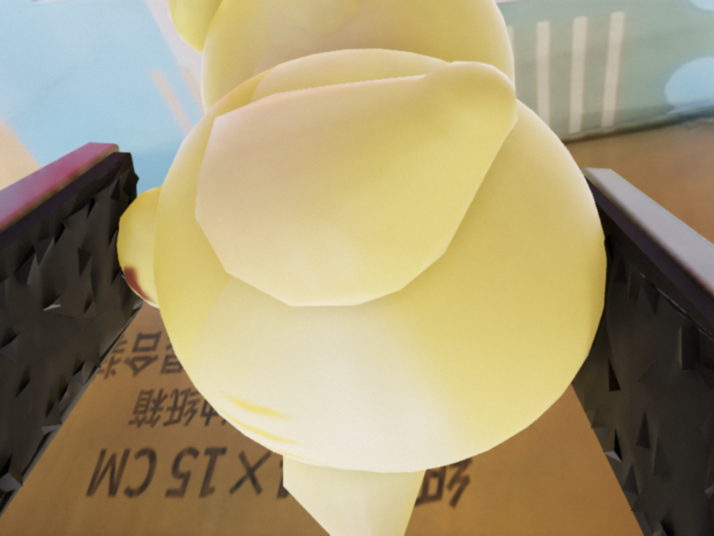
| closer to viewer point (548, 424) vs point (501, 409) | Point (501, 409). |
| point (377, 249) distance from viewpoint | 5.1 centimetres. |
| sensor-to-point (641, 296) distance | 6.3 centimetres. |
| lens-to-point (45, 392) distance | 6.8 centimetres. |
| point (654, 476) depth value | 6.0 centimetres. |
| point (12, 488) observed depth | 6.2 centimetres. |
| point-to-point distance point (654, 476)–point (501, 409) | 1.4 centimetres. |
